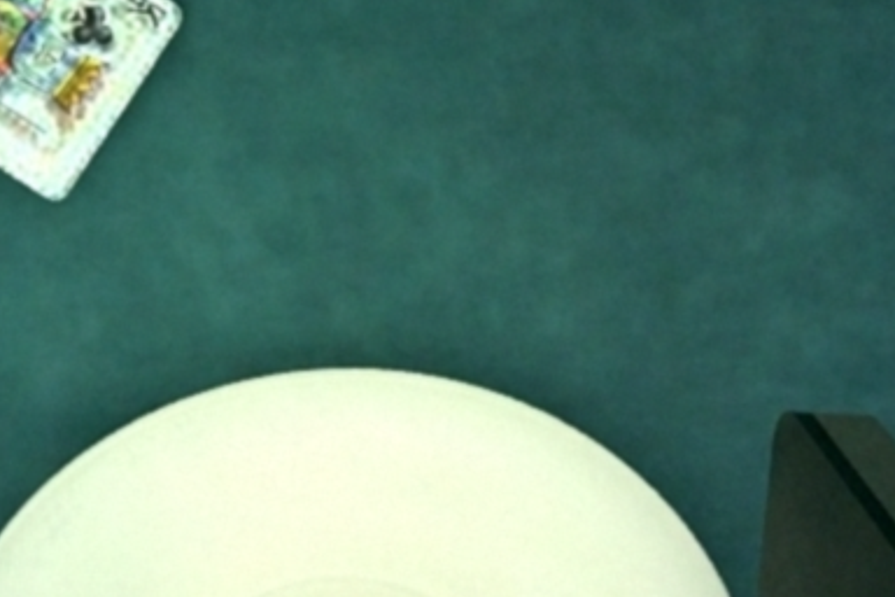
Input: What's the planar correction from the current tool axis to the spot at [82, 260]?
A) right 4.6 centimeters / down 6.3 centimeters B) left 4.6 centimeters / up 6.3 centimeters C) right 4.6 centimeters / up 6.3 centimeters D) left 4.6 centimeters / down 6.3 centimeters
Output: D
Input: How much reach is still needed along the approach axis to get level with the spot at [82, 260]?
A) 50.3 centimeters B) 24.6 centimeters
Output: B
